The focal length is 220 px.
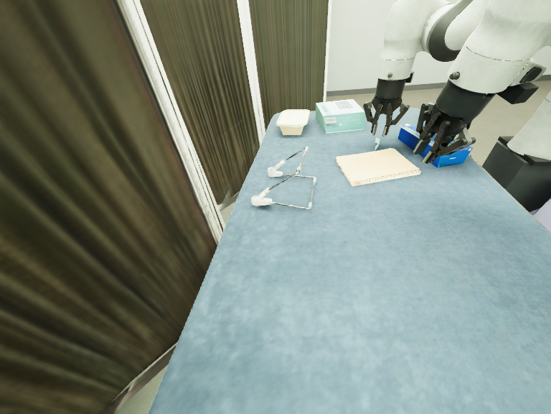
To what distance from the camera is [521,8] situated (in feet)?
0.88

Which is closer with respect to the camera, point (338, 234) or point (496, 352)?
point (496, 352)

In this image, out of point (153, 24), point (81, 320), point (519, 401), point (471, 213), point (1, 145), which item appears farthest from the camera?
point (153, 24)

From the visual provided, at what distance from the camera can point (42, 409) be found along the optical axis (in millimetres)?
555

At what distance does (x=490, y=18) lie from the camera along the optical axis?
0.30 m

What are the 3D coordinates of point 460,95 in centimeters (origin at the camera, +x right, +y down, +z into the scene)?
(30.8, -18.5, 36.4)

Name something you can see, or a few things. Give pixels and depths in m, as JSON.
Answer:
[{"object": "tan notebook", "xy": [398, 167], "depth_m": 0.659}, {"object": "wire stand", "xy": [258, 202], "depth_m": 0.583}, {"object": "white teal product box", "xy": [346, 122], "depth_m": 0.880}, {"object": "lidded container", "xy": [295, 116], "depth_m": 0.949}]

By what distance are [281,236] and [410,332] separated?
0.934 ft

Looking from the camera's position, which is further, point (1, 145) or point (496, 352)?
point (1, 145)

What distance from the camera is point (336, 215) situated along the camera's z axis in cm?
54.2

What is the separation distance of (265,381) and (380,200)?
467mm

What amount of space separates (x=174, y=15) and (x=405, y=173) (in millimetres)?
1027

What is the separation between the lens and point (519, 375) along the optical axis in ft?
0.95

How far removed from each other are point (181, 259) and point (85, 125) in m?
0.42

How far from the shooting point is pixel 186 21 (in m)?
0.90

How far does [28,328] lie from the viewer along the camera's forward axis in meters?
0.47

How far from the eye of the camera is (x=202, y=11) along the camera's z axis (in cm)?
92.4

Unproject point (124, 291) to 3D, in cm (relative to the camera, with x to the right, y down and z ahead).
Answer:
(-40.7, 22.7, 58.9)
